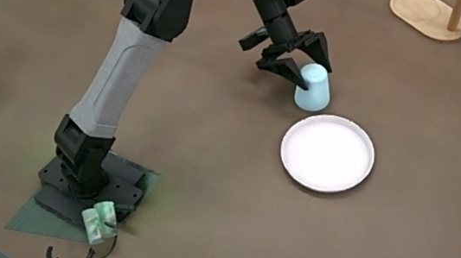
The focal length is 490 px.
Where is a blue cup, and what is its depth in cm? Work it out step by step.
Pixel: (311, 97)
Edges: (312, 63), (312, 111)
Apparent size = 111 - 63 = 48 px
Physical size ≈ 10.2 cm
Depth = focal length × physical size / apparent size = 490 × 10.2 / 48 = 104.1 cm
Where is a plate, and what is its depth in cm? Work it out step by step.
Pixel: (329, 168)
Edges: (281, 154), (373, 154)
Apparent size = 373 - 281 = 92 px
Physical size ≈ 18.3 cm
Depth = focal length × physical size / apparent size = 490 × 18.3 / 92 = 97.5 cm
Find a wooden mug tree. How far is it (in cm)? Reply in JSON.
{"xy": [443, 18], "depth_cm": 125.9}
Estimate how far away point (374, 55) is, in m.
1.18
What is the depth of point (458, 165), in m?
0.98
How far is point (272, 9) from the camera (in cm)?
97.8
